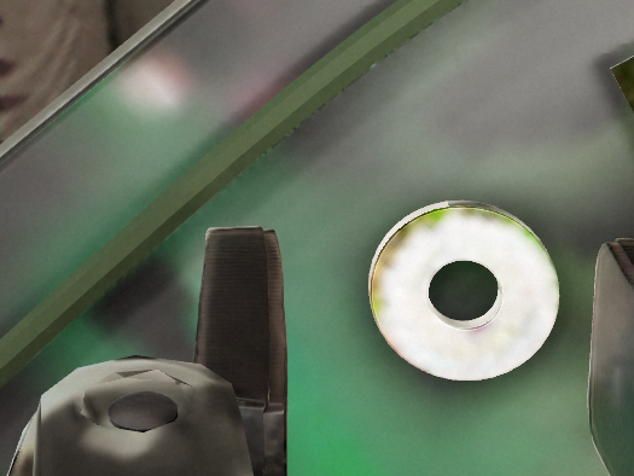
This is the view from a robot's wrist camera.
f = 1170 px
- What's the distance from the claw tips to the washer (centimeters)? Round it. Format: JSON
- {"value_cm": 2}
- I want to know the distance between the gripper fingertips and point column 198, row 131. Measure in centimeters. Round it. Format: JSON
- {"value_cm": 3}
